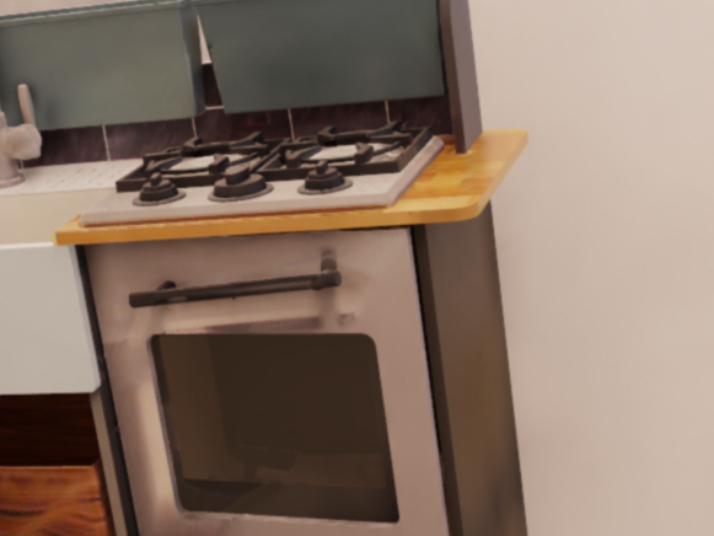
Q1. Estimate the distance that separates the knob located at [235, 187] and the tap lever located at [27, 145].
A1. around 0.33 m

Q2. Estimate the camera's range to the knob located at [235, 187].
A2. around 1.40 m

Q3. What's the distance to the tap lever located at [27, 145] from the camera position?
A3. around 1.63 m

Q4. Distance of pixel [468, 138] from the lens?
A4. around 1.52 m

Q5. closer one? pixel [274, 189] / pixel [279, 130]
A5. pixel [274, 189]

